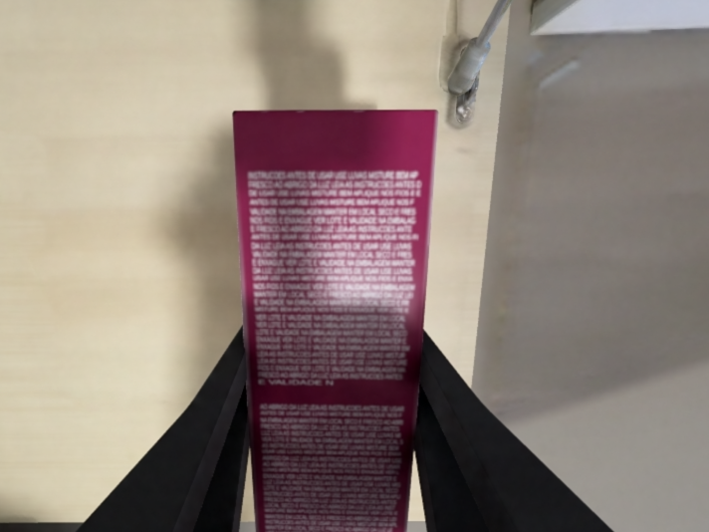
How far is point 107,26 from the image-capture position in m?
0.19

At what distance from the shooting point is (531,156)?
10.56 inches

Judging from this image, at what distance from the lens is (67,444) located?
252mm

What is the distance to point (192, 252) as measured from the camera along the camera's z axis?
0.749 ft

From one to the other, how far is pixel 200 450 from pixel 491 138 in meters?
0.24

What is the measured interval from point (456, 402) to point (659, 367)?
0.36m

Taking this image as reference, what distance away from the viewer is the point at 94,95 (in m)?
0.20

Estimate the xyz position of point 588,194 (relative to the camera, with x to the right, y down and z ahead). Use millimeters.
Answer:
(177, -55, 281)

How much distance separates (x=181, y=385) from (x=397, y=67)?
0.911 feet

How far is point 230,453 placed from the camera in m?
0.09

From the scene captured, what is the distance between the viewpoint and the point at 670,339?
1.062 ft

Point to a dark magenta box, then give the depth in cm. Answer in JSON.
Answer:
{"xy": [340, 313], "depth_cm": 8.8}

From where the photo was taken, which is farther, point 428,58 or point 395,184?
point 428,58

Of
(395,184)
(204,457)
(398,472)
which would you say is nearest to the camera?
(204,457)

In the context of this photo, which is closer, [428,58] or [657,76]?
[428,58]

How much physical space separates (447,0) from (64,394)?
393 millimetres

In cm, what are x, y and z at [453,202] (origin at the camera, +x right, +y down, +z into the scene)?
(6.6, -4.4, 24.1)

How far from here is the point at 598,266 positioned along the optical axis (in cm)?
29.8
